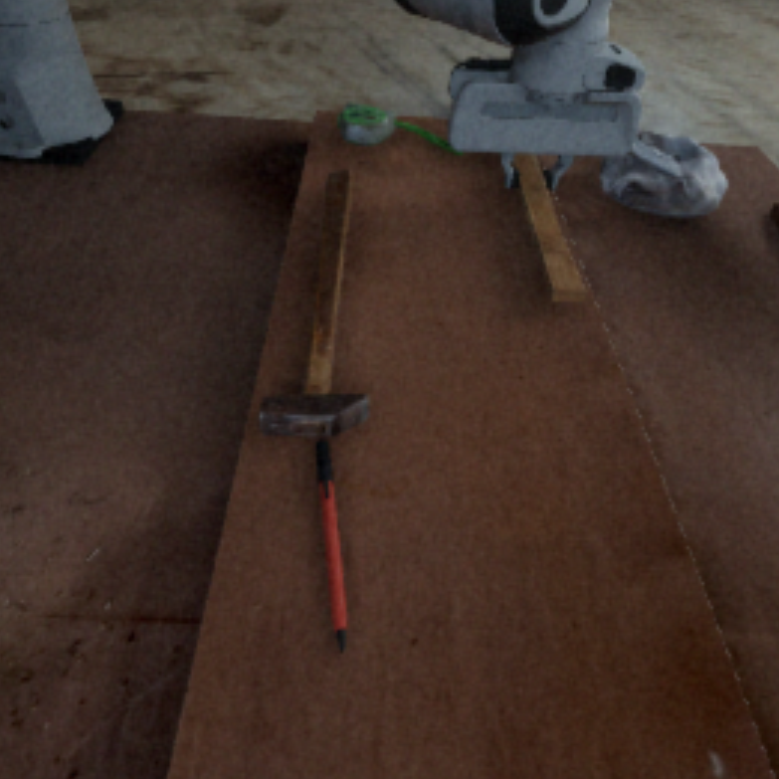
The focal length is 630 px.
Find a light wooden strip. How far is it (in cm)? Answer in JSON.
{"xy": [532, 180], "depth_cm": 71.4}
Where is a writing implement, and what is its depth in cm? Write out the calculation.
Pixel: (323, 473)
Edge pixels: (321, 439), (343, 653)
Size in pixels = √((343 − 321)² + (653 − 439)²) = 215 px
Actual size ≈ 14.2 cm
Depth = focal length × actual size / size in pixels = 630 × 14.2 / 215 = 41.6 cm
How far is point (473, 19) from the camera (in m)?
0.528
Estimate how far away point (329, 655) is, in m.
0.348
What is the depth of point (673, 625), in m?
0.372
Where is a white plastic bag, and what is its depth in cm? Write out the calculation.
Pixel: (679, 174)
Edge pixels: (600, 165), (728, 183)
Size in pixels = √((728 − 600)² + (183 − 165)²) = 129 px
Actual size ≈ 16.2 cm
Depth = focal length × actual size / size in pixels = 630 × 16.2 / 129 = 79.1 cm
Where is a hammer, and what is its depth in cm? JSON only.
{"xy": [285, 410], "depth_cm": 44.7}
